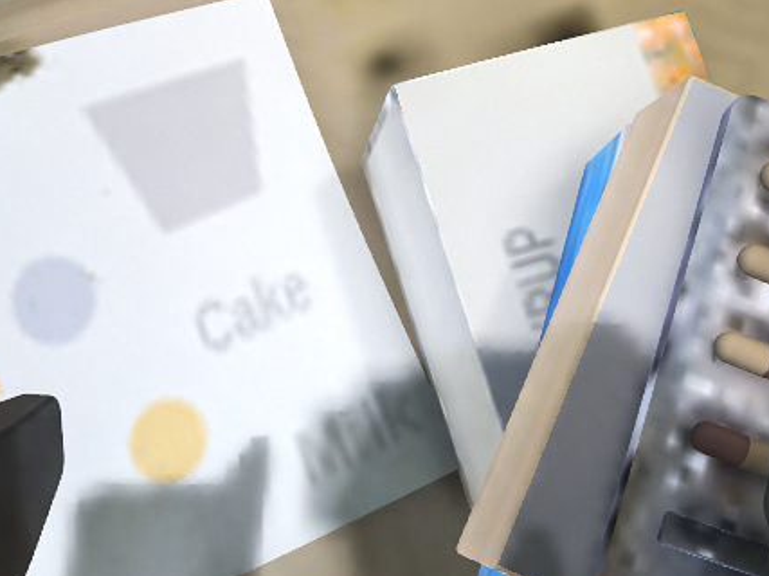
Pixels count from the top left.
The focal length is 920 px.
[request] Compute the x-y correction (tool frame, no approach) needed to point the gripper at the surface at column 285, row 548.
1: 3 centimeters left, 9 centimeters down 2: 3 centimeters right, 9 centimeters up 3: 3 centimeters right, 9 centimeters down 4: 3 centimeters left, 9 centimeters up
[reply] 1
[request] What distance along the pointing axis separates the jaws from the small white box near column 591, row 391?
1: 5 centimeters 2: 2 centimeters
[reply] 1
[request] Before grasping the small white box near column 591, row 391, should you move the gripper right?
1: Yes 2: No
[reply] 1
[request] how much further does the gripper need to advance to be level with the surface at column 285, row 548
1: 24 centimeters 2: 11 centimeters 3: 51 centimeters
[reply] 2
